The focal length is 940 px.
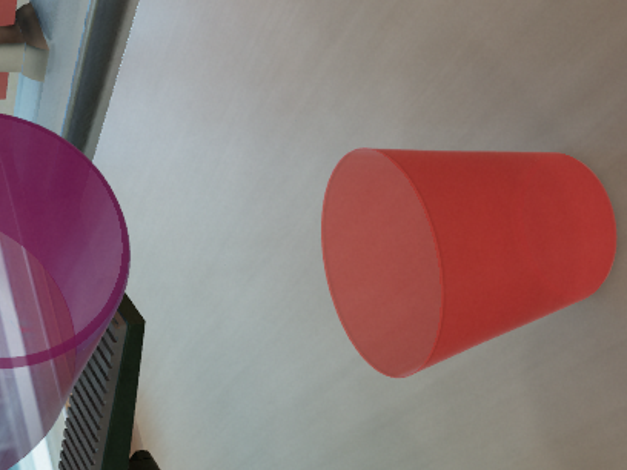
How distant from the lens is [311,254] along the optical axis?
0.551m

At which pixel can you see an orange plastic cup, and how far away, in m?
(492, 258), 0.291 m

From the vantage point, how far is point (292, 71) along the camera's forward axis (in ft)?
1.754

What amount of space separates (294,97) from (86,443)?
31.0 cm

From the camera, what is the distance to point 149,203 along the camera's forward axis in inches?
32.71

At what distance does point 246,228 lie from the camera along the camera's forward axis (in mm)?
635

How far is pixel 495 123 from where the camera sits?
377 millimetres

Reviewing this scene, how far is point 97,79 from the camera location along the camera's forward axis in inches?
35.78

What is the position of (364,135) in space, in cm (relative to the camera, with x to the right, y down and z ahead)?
(2.6, -4.9, 47.3)

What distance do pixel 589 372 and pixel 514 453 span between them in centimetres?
6.9

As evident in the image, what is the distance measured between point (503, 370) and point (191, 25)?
1.237 feet

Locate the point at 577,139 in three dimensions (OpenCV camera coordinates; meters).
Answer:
(0.094, -0.034, 0.337)

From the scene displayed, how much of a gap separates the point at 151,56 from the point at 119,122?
0.133 meters

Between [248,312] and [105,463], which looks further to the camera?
[248,312]

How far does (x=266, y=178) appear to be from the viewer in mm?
592

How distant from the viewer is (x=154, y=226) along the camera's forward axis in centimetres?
83.0
